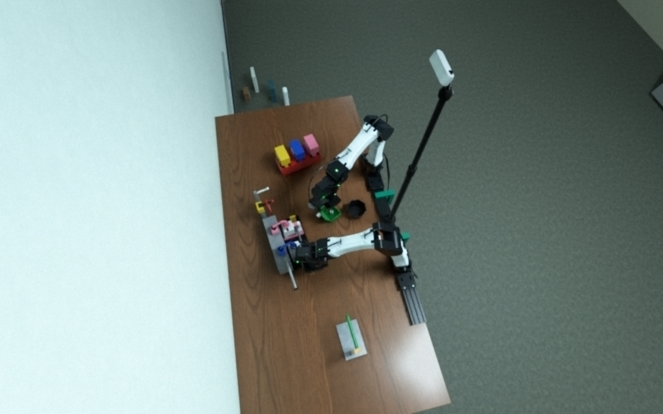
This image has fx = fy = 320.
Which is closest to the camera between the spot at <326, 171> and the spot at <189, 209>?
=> spot at <189, 209>
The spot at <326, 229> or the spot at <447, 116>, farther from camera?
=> spot at <447, 116>
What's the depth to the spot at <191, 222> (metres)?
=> 1.11
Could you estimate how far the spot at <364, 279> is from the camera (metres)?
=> 1.45
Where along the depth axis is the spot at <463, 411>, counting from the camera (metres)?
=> 1.88
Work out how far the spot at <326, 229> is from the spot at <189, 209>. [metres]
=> 0.65
